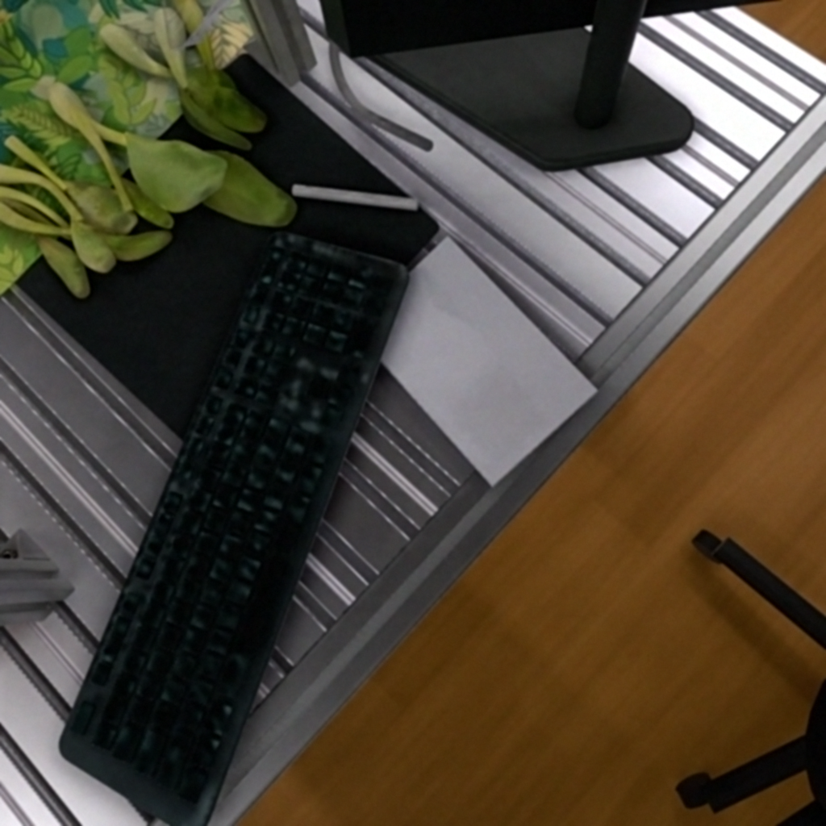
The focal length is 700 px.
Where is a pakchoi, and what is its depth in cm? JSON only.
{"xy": [96, 243], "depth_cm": 52.1}
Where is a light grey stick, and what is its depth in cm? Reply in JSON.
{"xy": [350, 195], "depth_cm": 52.0}
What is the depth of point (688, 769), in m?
1.093
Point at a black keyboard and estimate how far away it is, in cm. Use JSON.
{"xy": [315, 314], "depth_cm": 48.4}
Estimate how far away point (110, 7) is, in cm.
59.0
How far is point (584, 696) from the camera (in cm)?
113.0
